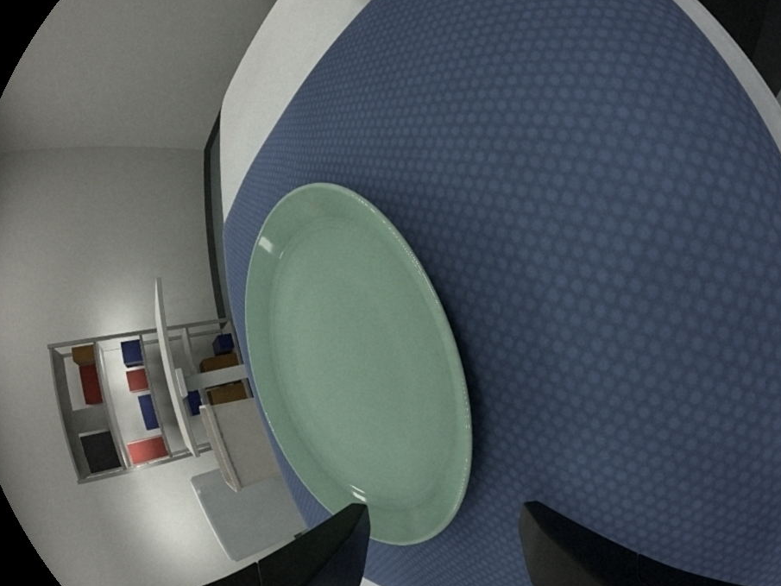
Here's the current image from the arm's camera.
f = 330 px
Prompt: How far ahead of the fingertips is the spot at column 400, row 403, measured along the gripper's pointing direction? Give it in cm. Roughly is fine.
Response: 7cm

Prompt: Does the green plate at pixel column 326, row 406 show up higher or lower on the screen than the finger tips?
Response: higher

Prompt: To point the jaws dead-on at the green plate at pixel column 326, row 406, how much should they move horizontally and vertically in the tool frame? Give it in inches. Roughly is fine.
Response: left: 3in, down: 1in

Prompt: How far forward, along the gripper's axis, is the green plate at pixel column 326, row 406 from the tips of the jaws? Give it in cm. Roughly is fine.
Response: 11cm

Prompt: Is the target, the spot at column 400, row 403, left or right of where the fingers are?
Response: left

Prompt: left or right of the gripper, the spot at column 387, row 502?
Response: left

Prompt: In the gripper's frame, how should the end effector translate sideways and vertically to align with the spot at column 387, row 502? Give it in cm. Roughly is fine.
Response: left: 3cm, down: 7cm

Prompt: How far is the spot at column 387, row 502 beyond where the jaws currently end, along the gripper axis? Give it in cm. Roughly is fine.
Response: 8cm

